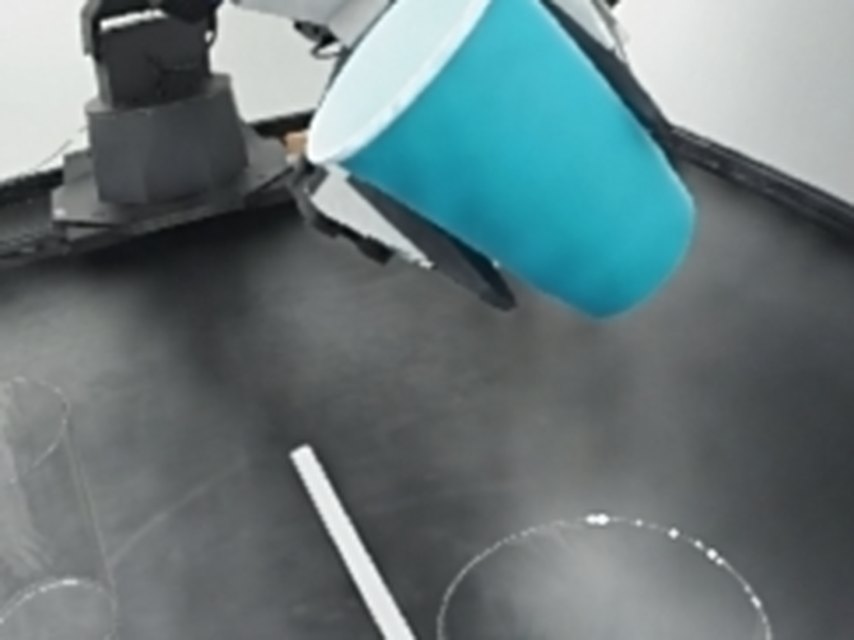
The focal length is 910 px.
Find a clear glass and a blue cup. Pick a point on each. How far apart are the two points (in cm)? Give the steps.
Clear glass: at (5, 529), depth: about 25.3 cm
Blue cup: at (540, 138), depth: about 25.5 cm
Gap across the image: about 20.3 cm
Depth gap = 25.5 - 25.3 = 0.2 cm
Straight-line distance = sqrt(gap across the image^2 + depth gap^2) = sqrt(20.3^2 + 0.2^2) = 20.3 cm
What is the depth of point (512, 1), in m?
0.239
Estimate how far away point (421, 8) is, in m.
0.293
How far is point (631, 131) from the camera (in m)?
0.280
